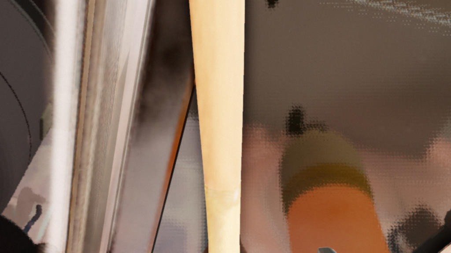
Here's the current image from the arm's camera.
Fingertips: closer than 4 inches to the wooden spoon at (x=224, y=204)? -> yes
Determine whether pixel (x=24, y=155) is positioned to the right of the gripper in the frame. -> no
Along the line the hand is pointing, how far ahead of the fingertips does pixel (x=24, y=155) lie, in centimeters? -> about 6.1 centimeters
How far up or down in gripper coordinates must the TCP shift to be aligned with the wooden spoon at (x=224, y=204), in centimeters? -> 3.5 centimeters down
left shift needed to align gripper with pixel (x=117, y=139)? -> yes
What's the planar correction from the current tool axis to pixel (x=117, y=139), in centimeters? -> 8.2 centimeters left and 9.5 centimeters down
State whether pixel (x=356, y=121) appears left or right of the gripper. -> right
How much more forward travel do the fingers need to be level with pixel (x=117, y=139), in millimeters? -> about 239 millimeters
